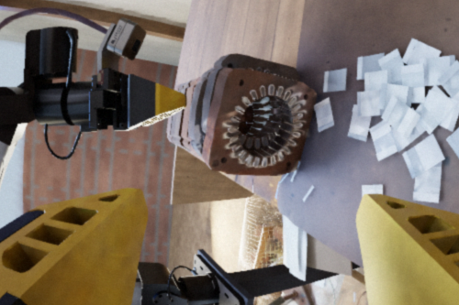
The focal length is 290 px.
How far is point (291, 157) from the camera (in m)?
0.357
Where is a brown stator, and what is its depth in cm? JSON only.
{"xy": [229, 87], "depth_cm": 29.3}
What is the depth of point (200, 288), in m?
0.438
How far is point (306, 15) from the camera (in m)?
0.390
